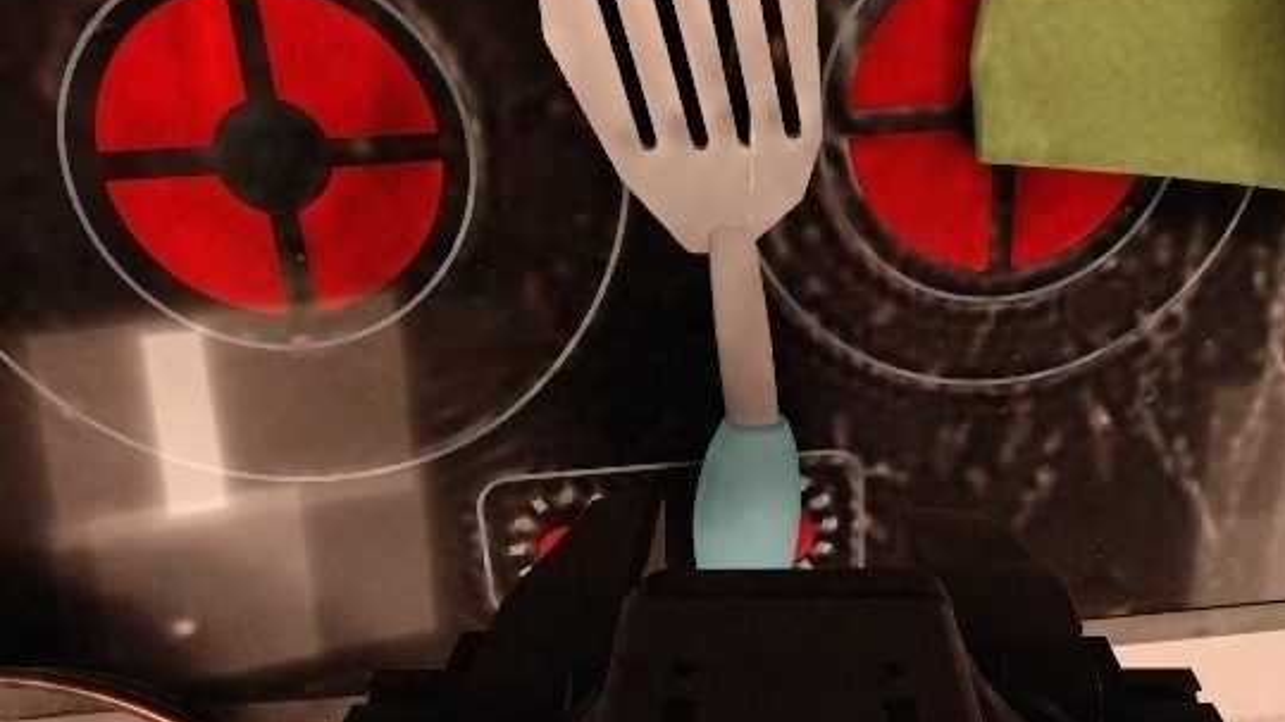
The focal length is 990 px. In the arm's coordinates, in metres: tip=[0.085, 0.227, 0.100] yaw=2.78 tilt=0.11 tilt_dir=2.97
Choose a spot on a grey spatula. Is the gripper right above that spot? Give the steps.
Grey spatula: at (733, 520)
Where the gripper would land: (769, 506)
Gap right in the image ≈ -0.007 m
Gap up in the image ≈ -0.002 m
Image right, in the arm's axes = (cos(yaw), sin(yaw)) = (cos(2.78), sin(2.78)) = (-0.935, 0.354)
Image up, in the arm's axes = (-sin(yaw), cos(yaw)) = (-0.354, -0.935)
Move = gap right * image right + gap up * image up = -0.007 * (-0.935, 0.354) + (-0.002) * (-0.354, -0.935) = (0.007, -0.001) m
Target = tip + move = (0.085, 0.227) + (0.007, -0.001) = (0.092, 0.226) m
Length of the move = sqrt(0.007^2 + (-0.001)^2) = 0.007 m
Lined up (within 0.02 m)? 0.007 < 0.02, so yes
